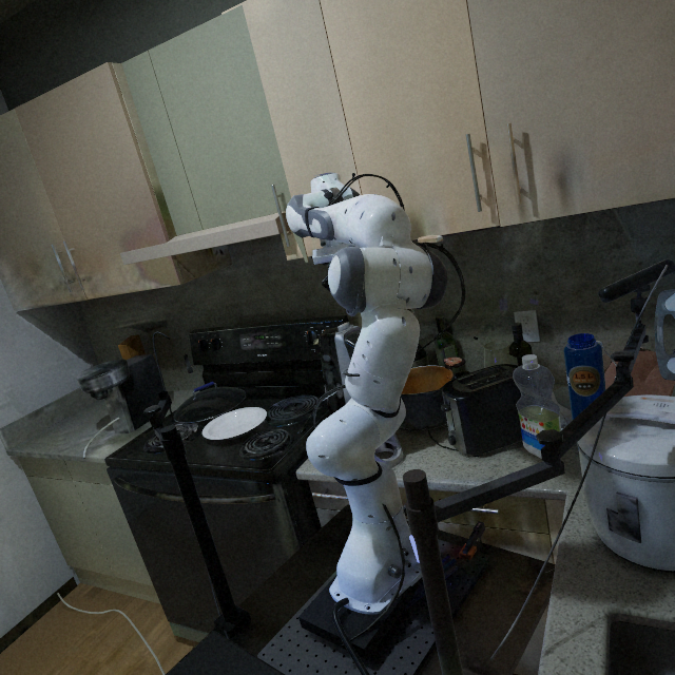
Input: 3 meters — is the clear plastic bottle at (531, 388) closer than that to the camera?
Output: yes
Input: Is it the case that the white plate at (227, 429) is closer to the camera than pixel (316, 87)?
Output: no
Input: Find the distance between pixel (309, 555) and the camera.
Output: It's 1.36 meters away.
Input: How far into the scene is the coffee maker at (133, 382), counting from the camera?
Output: The coffee maker at (133, 382) sits about 2.31 meters away.
